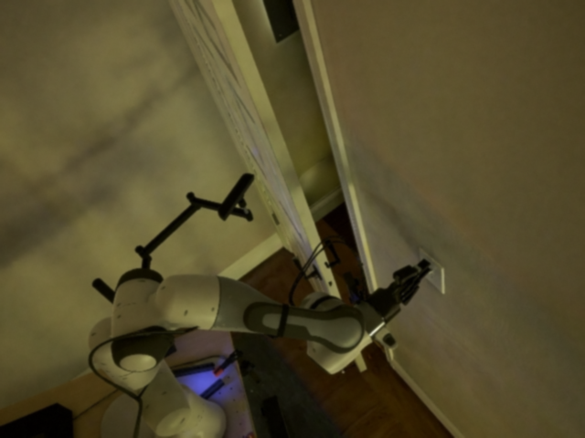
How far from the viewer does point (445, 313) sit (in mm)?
1427

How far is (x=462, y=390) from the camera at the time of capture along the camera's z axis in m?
1.755

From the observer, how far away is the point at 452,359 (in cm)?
164.2

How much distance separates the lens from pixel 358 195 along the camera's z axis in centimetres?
144.2

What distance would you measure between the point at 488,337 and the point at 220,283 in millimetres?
663

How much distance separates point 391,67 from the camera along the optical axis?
2.926ft

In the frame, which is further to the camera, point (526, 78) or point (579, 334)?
point (579, 334)

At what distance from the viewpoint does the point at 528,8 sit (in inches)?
22.74

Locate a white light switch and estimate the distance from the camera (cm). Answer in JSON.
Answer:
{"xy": [438, 279], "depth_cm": 130.5}

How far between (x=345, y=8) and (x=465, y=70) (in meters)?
0.272

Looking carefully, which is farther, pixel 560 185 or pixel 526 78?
pixel 560 185

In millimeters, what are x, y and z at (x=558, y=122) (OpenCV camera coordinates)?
(323, -117, 644)

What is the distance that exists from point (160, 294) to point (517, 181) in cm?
66.6

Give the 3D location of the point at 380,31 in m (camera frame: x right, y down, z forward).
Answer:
(0.141, -0.301, 0.852)

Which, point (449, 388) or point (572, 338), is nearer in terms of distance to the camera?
point (572, 338)

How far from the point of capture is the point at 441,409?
221.4cm

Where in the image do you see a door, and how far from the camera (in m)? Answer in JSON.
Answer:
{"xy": [269, 151], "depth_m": 1.401}

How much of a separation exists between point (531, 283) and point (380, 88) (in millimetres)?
439

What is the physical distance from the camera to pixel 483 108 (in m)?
0.749
